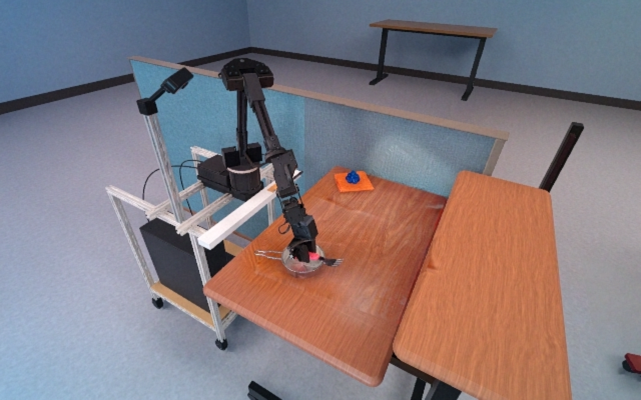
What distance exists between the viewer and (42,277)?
58.02 inches

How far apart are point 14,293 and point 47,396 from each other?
1.976 ft

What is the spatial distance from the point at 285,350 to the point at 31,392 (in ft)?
2.843

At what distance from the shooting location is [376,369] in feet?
1.785

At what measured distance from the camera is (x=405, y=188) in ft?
3.342

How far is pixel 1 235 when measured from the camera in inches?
66.83

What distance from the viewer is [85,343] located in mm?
1219

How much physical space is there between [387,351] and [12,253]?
6.447 ft

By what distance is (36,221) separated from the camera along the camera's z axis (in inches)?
70.81

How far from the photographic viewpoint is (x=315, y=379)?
3.712ft

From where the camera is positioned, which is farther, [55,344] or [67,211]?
[67,211]

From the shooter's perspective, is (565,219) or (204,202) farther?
(565,219)

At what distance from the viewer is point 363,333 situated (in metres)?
0.599

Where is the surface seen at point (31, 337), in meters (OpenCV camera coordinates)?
(-1.131, 0.539, 1.233)

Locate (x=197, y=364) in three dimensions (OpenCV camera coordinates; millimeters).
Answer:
(-454, 609, 1164)

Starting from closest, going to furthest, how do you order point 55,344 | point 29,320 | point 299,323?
point 299,323 → point 55,344 → point 29,320

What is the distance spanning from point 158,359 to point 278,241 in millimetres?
794

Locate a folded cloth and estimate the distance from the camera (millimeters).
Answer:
(342, 185), 1004 millimeters
